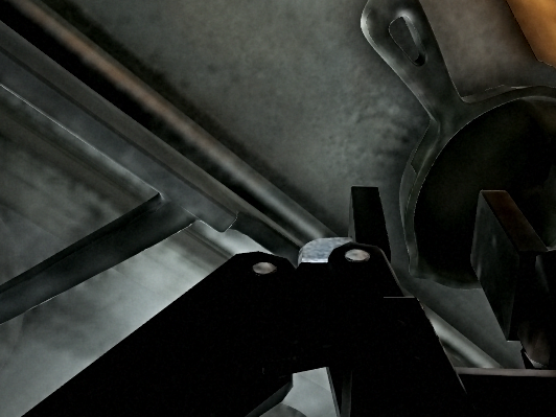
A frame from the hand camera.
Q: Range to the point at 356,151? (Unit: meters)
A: Roughly 0.256 m.
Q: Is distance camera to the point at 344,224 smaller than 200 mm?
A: No.
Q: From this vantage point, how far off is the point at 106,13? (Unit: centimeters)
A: Roughly 20.0 cm.
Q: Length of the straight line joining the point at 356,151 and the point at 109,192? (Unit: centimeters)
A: Roughly 9.8 cm.
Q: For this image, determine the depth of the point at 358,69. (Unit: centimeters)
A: Roughly 23.8 cm.
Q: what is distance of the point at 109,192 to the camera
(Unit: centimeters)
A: Roughly 25.3 cm.
